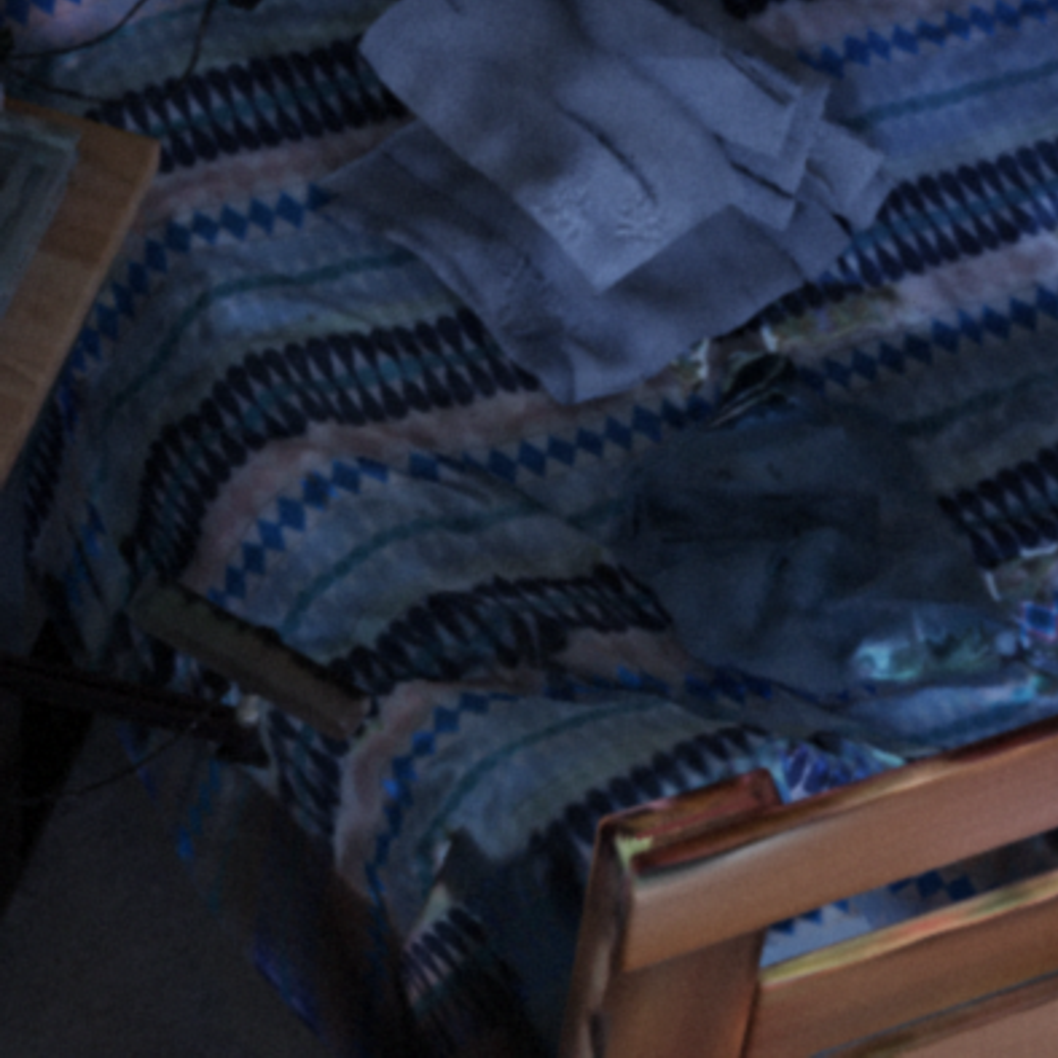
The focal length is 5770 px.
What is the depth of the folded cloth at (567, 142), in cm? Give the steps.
Actual size ≈ 39.6 cm
Edges: (392, 8), (772, 300)
Size in the image = √((772 - 392)² + (300 - 8)²) = 479 px
Depth = focal length · actual size / size in the image = 5770 · 39.6 / 479 = 477.0 cm
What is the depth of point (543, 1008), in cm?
430.2
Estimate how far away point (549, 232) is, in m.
4.556
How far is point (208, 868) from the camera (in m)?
4.672
